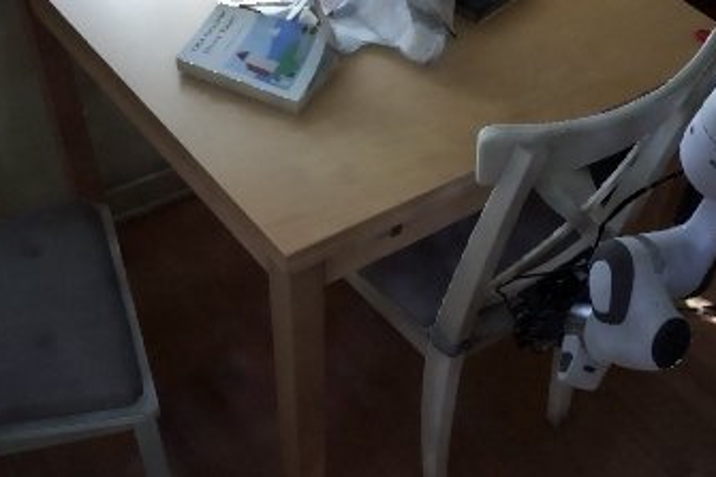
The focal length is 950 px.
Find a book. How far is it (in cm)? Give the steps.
Position in the image: (270, 56)
Edge pixels: (199, 28), (328, 76)
Size in the image = sqrt((328 - 199)**2 + (76 - 28)**2) = 138 px
True size ~ 20.3 cm
Depth = focal length * true size / size in the image = 950 * 20.3 / 138 = 139.7 cm
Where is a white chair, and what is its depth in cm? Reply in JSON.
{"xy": [88, 422], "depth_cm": 133.8}
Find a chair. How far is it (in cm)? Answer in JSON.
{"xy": [590, 137], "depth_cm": 115.5}
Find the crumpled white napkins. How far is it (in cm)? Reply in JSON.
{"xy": [313, 11], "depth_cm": 140.9}
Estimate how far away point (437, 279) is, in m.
1.530
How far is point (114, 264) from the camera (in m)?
1.525
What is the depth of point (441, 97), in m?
1.401
